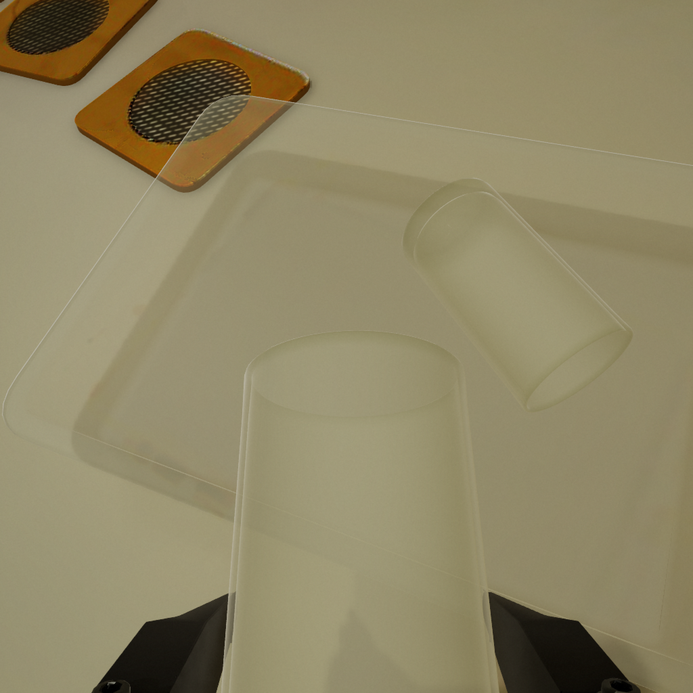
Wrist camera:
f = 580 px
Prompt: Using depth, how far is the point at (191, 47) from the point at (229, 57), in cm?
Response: 4.1

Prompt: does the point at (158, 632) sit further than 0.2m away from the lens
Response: no

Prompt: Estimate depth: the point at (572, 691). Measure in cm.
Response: 9.1

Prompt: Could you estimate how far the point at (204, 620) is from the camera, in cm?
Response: 11.7

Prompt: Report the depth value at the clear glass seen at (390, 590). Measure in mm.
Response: 115

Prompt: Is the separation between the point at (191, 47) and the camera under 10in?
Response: no

